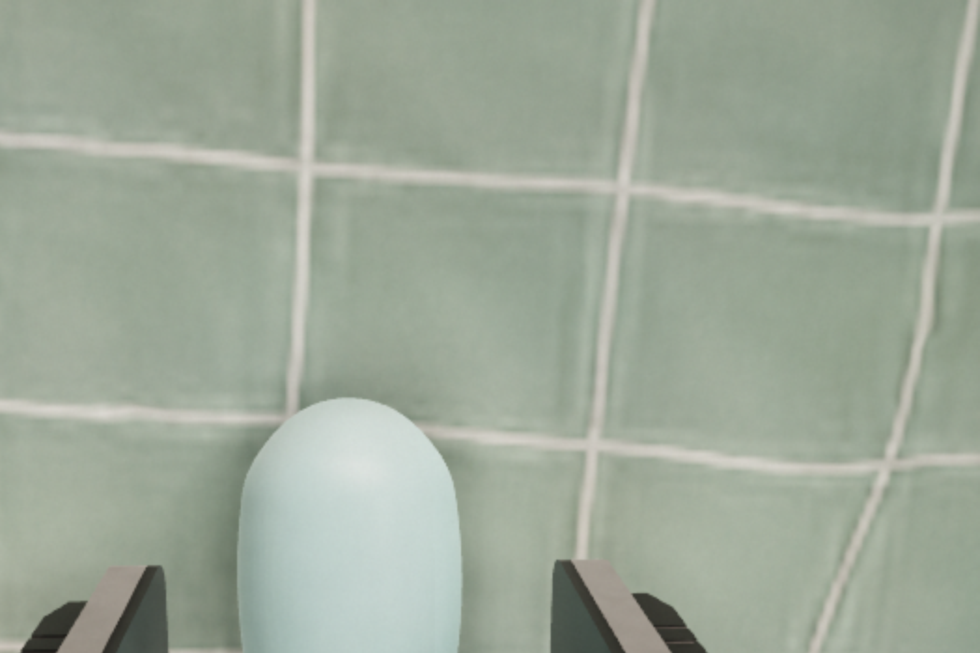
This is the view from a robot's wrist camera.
Q: What depth does the camera see the point at x=603, y=458 at (inches)?
A: roughly 6.7 inches
Q: How far is the point at x=936, y=75 from the end effector fingertips (inches)?
A: roughly 4.6 inches
Q: tcp to the point at x=736, y=286 along the approach axis, how far
(in inches)
A: roughly 0.9 inches
Q: Tell me the up/down offset of the point at x=603, y=458 relative to the end effector's line of sight in the wrist image. (in inches)
A: up: 0.7 inches
Q: Which direction, left or right, aligns the end effector with the point at x=736, y=286?
A: right
